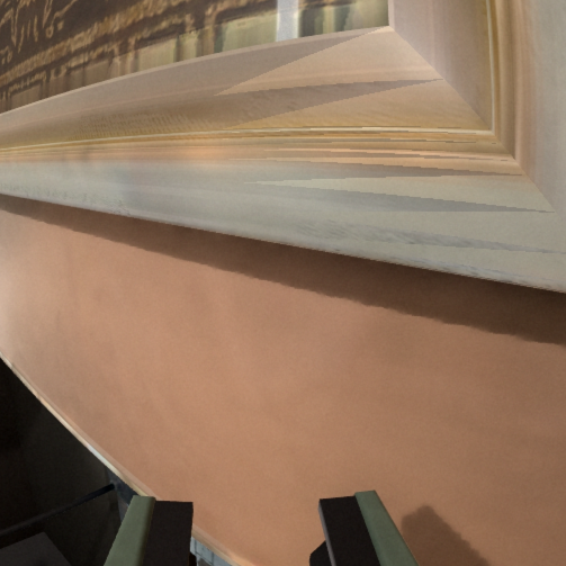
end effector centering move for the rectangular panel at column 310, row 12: Right: 1.3 cm / up: 10.9 cm
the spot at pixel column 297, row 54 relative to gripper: Right: 1.0 cm / up: 9.9 cm / forward: 3.1 cm
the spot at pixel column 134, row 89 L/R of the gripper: Left
